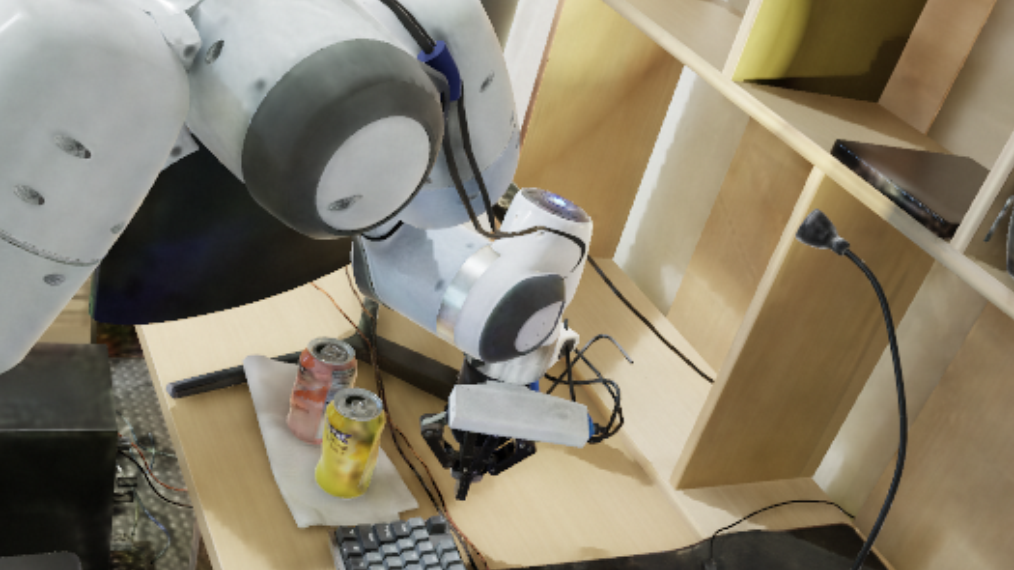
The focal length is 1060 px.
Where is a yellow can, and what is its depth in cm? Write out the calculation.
Position in the image: (354, 439)
Endpoints: (337, 498), (361, 388)
Apparent size = √((361 - 337)² + (498 - 388)²) = 113 px
True size ≈ 12.6 cm
Depth = focal length × true size / apparent size = 1060 × 12.6 / 113 = 118.2 cm
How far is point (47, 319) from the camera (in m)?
0.528
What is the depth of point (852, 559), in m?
1.358
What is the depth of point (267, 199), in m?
0.520
